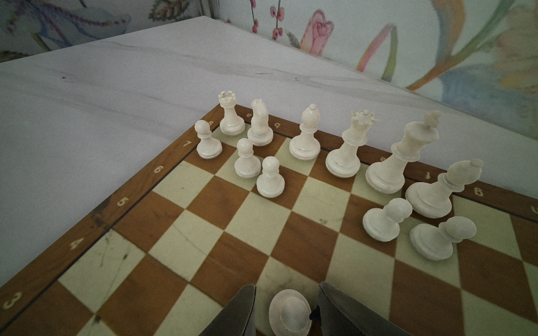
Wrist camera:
depth to the spot at pixel <365, 293>:
77 mm
depth to the spot at pixel <335, 184>:
111 mm
depth to the spot at pixel <227, 169>:
117 mm
TCP aim correction toward the spot at pixel <335, 184>:
right 32 mm and up 32 mm
